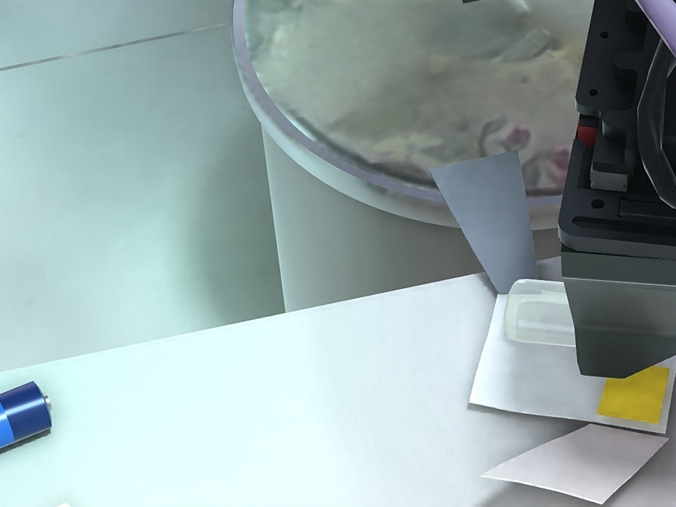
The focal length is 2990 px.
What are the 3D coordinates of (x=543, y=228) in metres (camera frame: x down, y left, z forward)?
(-0.011, -0.087, 1.259)

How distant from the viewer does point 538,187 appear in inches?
49.48

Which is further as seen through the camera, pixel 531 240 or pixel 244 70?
pixel 244 70

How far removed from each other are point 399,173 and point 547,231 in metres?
0.068

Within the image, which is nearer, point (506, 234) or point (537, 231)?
point (506, 234)

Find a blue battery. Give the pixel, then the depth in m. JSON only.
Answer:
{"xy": [16, 410], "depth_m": 0.833}

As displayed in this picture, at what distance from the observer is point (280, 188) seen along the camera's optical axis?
135.9 centimetres

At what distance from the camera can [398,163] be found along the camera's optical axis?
127.2cm

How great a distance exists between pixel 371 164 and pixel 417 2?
10.0cm

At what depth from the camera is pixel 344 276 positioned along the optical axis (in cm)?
134.2

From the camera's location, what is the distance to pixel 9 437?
834 millimetres

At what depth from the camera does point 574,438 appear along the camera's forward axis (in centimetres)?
81.9

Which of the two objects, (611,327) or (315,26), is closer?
(611,327)

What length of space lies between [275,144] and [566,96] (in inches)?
5.33

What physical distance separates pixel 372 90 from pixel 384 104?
0.035ft

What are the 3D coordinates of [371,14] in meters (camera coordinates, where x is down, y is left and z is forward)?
(-0.107, -0.015, 1.334)

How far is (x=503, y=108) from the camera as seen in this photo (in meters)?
1.288

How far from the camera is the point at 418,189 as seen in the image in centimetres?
126.1

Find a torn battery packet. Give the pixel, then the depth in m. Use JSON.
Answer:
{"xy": [511, 373], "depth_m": 0.841}
